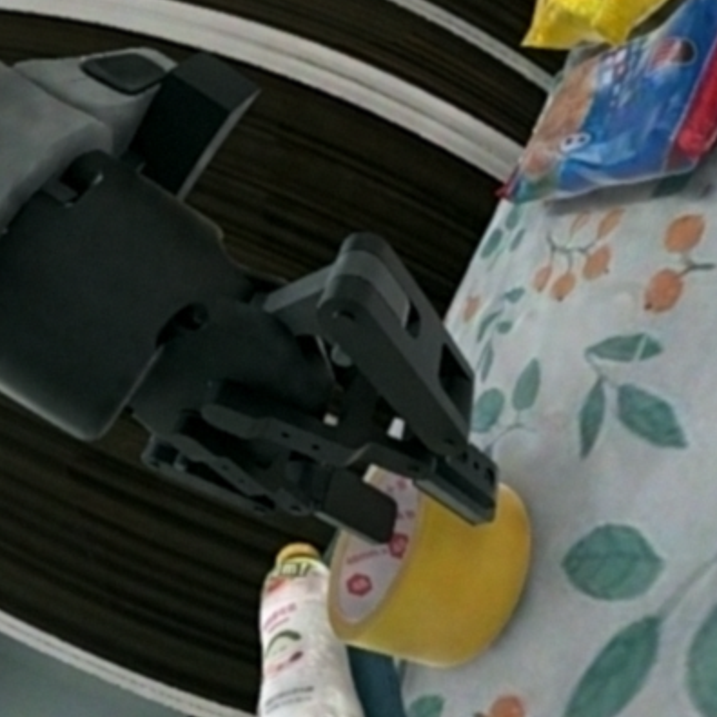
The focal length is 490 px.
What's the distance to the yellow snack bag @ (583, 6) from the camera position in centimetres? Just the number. 28.9
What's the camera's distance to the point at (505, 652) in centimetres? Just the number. 16.4
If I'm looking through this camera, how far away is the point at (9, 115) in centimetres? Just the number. 8.6
